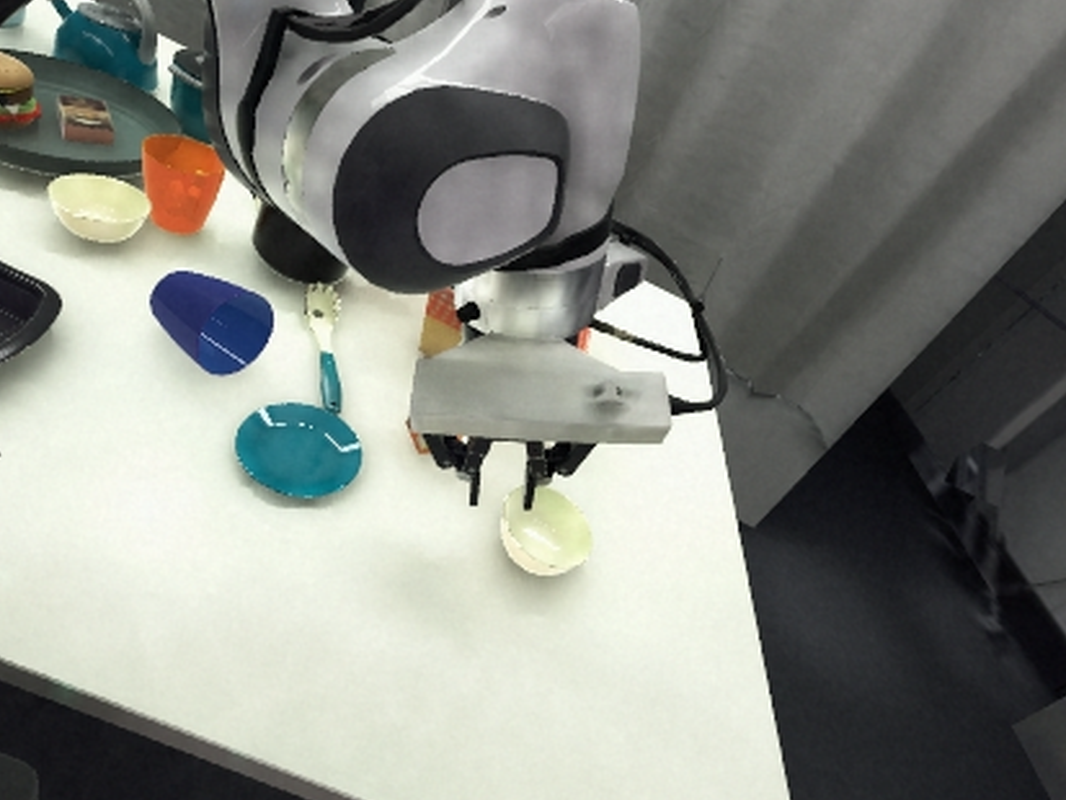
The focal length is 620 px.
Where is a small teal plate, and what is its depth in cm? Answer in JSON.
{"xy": [269, 440], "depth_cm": 50.4}
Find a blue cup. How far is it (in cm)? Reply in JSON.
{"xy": [228, 334], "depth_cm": 56.5}
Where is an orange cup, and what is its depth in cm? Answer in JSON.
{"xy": [187, 192], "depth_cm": 61.8}
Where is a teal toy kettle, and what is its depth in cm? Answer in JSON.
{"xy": [130, 60], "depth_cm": 81.1}
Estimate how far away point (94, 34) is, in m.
0.783
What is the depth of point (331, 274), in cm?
67.3
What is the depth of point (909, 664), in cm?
186.0
